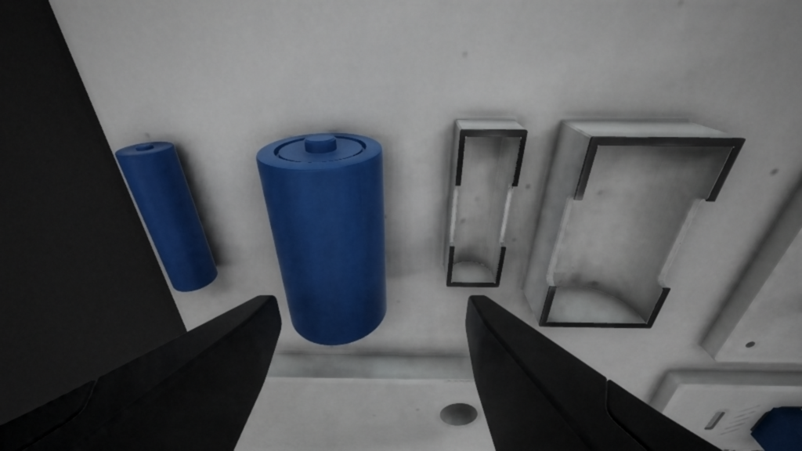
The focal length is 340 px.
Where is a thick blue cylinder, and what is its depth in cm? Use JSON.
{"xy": [337, 243], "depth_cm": 8.8}
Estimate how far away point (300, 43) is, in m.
0.094
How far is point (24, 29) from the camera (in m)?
0.099
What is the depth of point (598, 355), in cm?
15.3
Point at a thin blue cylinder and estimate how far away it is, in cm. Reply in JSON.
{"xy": [182, 246], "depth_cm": 11.2}
